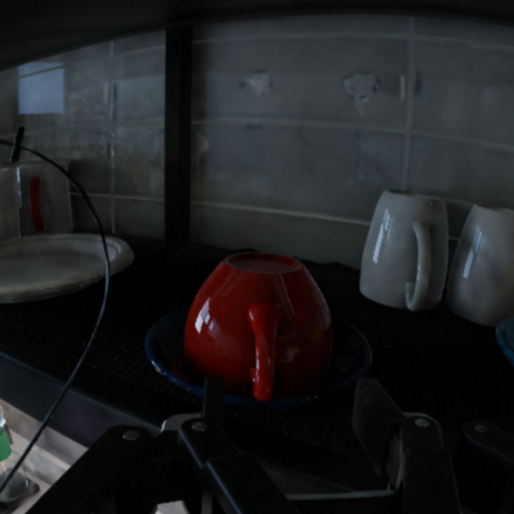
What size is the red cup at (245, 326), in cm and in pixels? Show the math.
True size: about 8.3 cm
Edges: (185, 326), (331, 326)
Apparent size = 331 - 185 = 146 px
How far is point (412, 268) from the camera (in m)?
0.357
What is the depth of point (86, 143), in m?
0.620
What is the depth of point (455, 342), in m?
0.319
